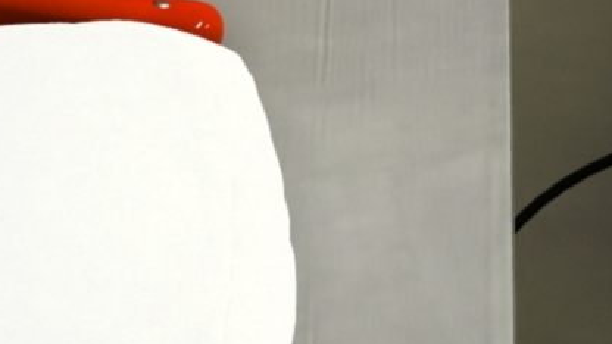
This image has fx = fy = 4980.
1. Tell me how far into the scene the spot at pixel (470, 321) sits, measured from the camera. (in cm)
Approx. 114.3 centimetres
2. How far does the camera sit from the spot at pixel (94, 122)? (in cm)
Approx. 113.3 centimetres
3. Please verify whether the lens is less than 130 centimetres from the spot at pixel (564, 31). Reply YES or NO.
NO
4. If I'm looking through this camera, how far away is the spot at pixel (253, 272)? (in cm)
Approx. 110.2 centimetres
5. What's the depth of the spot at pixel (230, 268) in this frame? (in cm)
Approx. 109.7 centimetres
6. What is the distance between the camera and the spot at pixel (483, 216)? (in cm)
Approx. 117.6 centimetres
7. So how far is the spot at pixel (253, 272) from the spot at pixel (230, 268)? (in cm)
Approx. 0.7 centimetres
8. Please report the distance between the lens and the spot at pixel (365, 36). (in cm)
Approx. 123.2 centimetres
